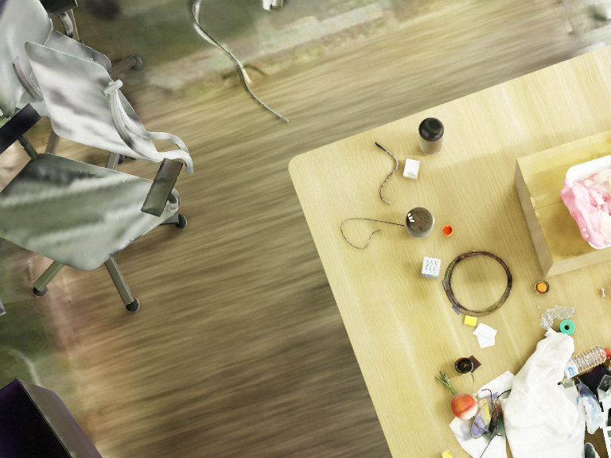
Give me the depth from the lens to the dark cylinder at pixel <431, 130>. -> 4.20 m.
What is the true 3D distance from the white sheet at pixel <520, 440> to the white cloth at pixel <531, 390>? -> 0.16 m.
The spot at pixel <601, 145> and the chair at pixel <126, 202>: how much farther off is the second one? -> 0.63 m.
